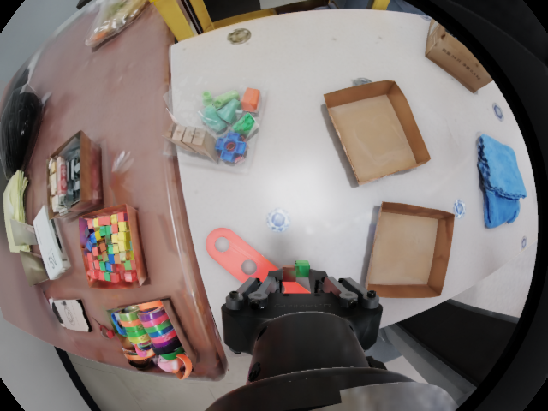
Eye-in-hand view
Can you tell how far the spot at (128,213) is from the camera in cm?
Answer: 28.3 centimetres from the camera.
What's the distance to the black bag at (32,133) from the camera position in cm?
Answer: 32.6 centimetres or so.
What's the distance from my viewpoint to the brown cardboard tray at (369,127) in cm?
Answer: It's roughly 30.9 centimetres from the lens.
which of the spot at (271,329) and the spot at (485,76) does the camera see from farther away
Answer: The spot at (485,76) is further.
what depth is the spot at (169,357) at
Measure in cm.
Answer: It's roughly 25.7 centimetres from the lens.
